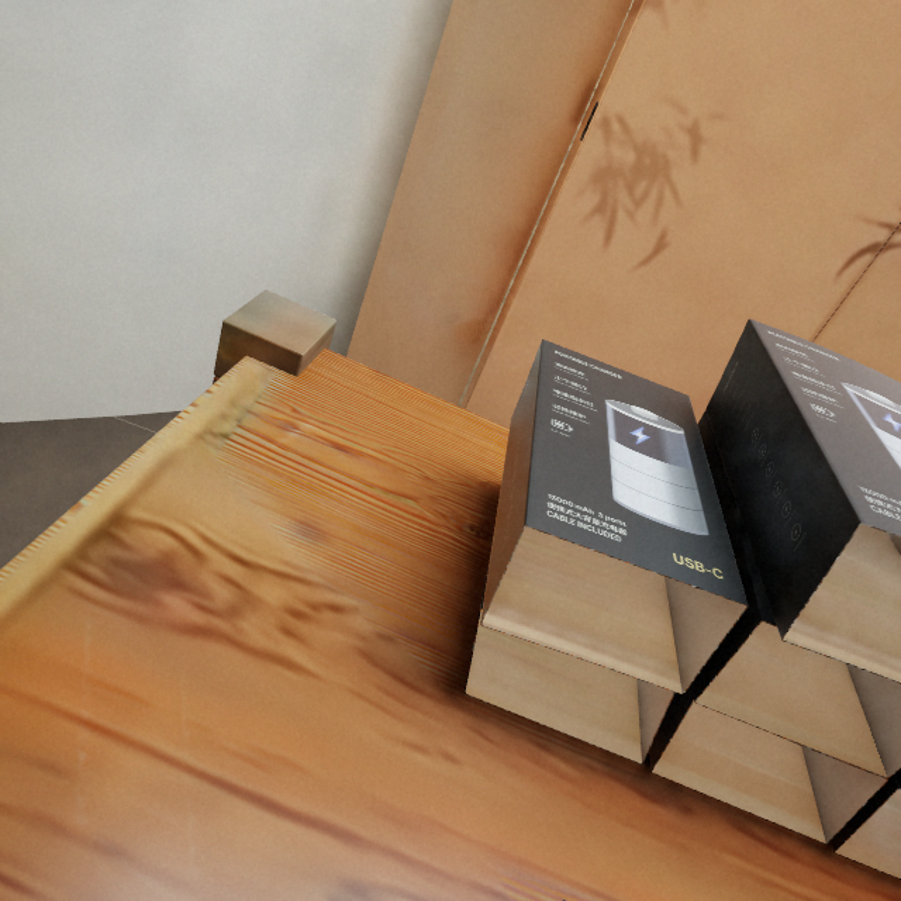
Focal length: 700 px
Q1. Estimate the box @ (x=566, y=531)'s real width, not how big it looks in the image.
[a] 6.2 cm
[b] 3.3 cm
[c] 11.9 cm
A1. [c]

Q2. Say the depth of the box @ (x=566, y=531).
[a] 106.3 cm
[b] 55.4 cm
[c] 28.8 cm
[d] 204.2 cm
A2. [c]

